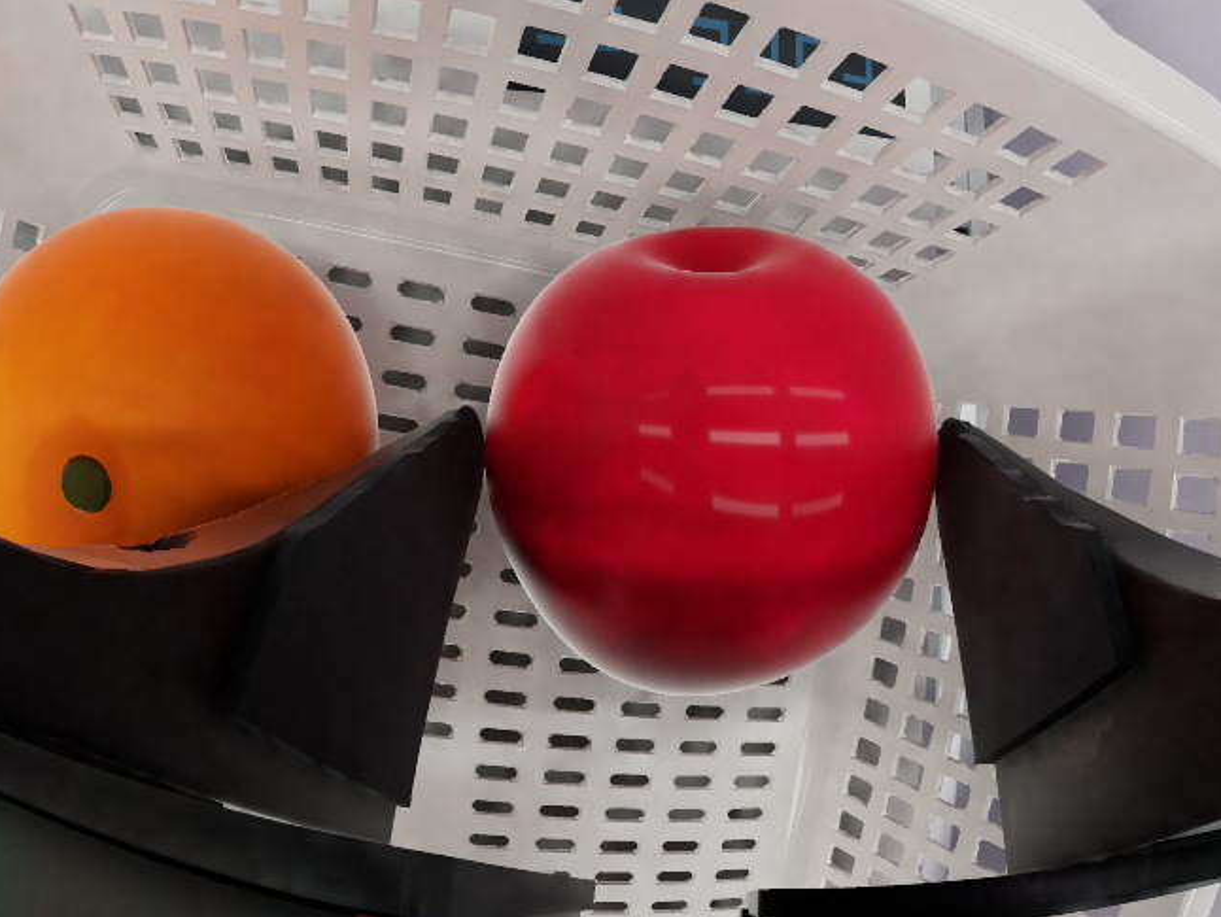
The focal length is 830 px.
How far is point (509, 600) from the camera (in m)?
0.174
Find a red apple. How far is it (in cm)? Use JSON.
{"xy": [722, 483], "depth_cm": 10.5}
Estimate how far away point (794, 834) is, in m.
0.194
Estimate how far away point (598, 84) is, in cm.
11.7
